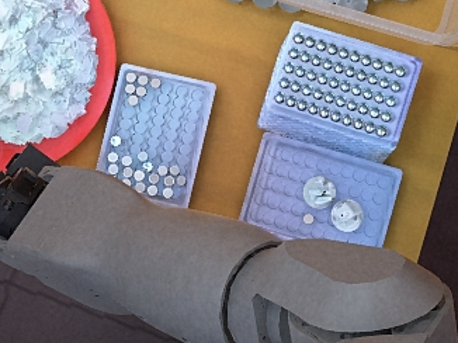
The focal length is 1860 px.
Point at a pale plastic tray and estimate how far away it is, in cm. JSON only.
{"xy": [377, 191], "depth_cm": 186.3}
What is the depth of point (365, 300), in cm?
129.0
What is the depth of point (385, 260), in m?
1.324
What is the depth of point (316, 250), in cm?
135.8
